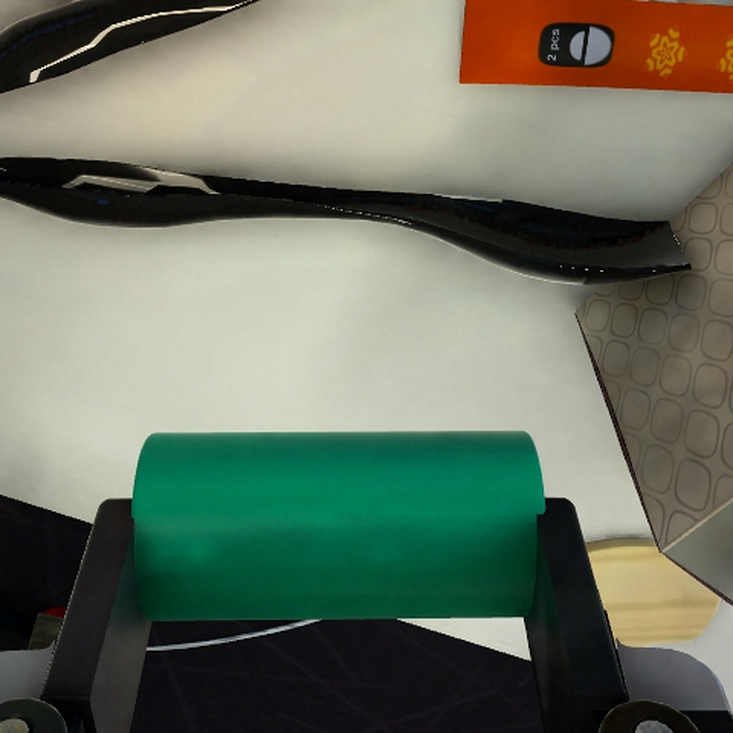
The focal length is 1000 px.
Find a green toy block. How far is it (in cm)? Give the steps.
Pixel: (330, 506)
Edge pixels: (134, 527), (537, 524)
Size in the image = sqrt((537 - 134)**2 + (527 - 524)**2) = 403 px
Real size ~ 5.8 cm
Depth = focal length * real size / size in the image = 1000 * 5.8 / 403 = 14.4 cm
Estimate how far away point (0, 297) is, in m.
0.373
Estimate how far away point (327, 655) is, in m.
1.583
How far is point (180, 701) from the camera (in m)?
1.638
